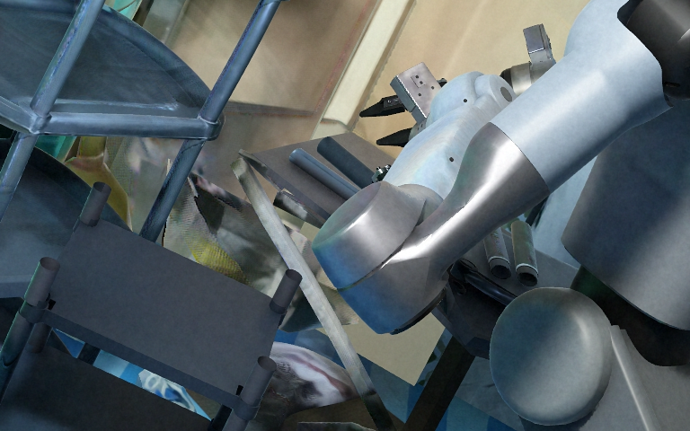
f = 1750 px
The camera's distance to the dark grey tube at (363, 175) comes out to 2.19 meters.
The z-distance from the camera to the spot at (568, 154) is 1.58 meters.
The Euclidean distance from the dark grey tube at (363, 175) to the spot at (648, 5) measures 0.67 meters.
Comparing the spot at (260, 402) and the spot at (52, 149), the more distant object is the spot at (52, 149).
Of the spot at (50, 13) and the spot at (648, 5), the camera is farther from the spot at (50, 13).
